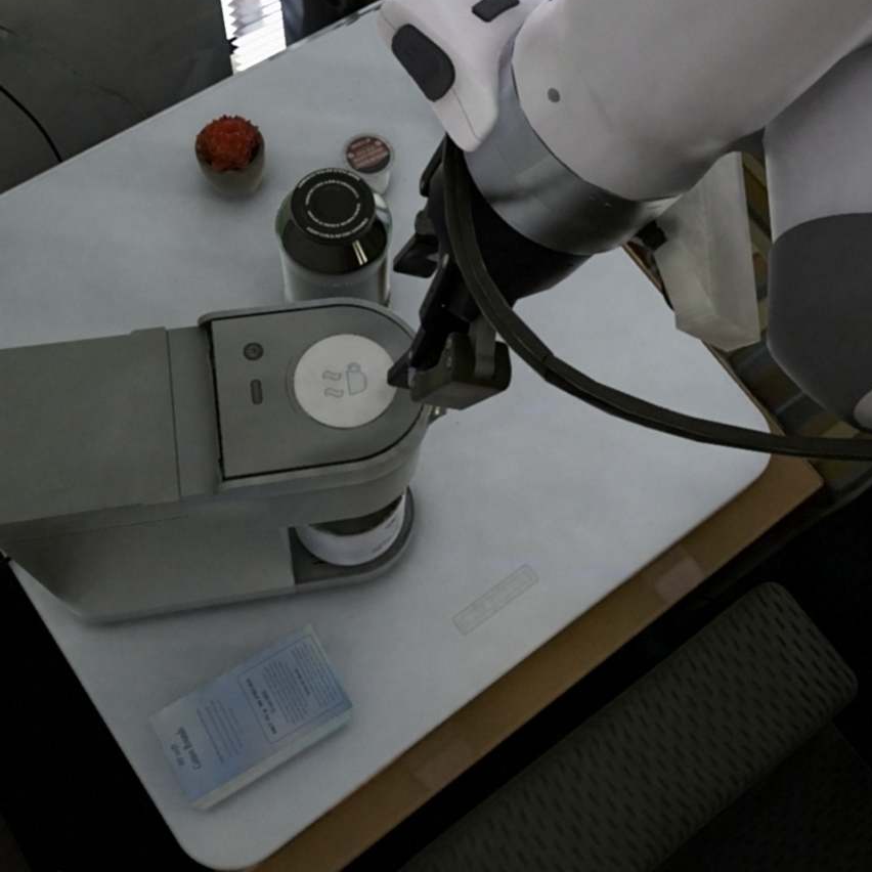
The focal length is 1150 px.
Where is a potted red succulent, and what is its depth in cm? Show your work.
Pixel: (242, 151)
Edges: (229, 115), (229, 196)
Apparent size = 196 - 115 = 81 px
Actual size ~ 7.6 cm
Depth = focal length * actual size / apparent size = 1150 * 7.6 / 81 = 107.9 cm
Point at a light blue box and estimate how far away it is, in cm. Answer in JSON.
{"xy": [297, 692], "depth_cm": 82.6}
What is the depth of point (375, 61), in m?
1.16
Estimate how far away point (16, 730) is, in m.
1.49
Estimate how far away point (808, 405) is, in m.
1.12
